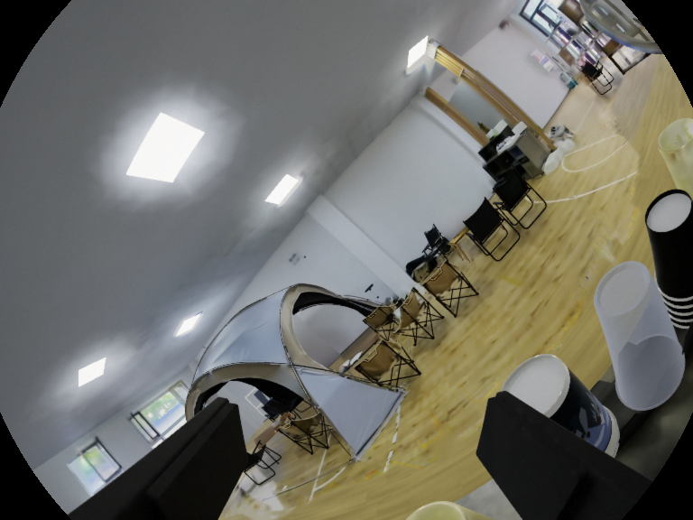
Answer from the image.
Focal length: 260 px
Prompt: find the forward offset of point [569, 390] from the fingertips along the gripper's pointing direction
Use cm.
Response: Something like 5.5 cm.

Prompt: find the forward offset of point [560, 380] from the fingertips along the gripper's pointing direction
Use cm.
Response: Something like 6.5 cm.

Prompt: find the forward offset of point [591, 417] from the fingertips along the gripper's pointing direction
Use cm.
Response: Something like 5.0 cm.

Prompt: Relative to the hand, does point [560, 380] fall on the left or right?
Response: From what I can see, right.

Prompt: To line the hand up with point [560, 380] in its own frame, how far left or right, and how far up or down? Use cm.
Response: The sideways and vertical offset from the gripper's axis to point [560, 380] is 14.4 cm to the right and 3.1 cm down.

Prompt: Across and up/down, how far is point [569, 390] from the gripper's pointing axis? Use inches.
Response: You'd move 5.7 in to the right and 1.4 in down.

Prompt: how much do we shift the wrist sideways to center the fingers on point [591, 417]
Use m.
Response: Around 0.180 m to the right.

